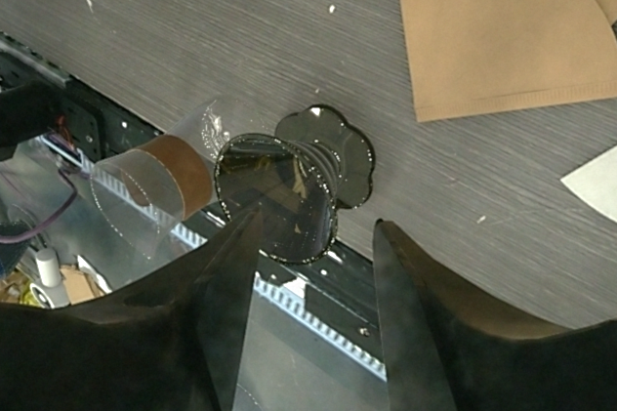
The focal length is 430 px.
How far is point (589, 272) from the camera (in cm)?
29.4
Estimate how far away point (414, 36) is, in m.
0.278
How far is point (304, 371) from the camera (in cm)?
53.7
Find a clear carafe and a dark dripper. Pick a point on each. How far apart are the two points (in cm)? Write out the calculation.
Clear carafe: at (184, 160), depth ≈ 32.5 cm
Dark dripper: at (323, 142), depth ≈ 34.1 cm
Offset in the image plane ≈ 10.7 cm
Depth offset = 34.1 - 32.5 = 1.6 cm
Straight-line distance = √(offset in the image plane² + depth offset²) = √(10.7² + 1.6²) = 10.8 cm
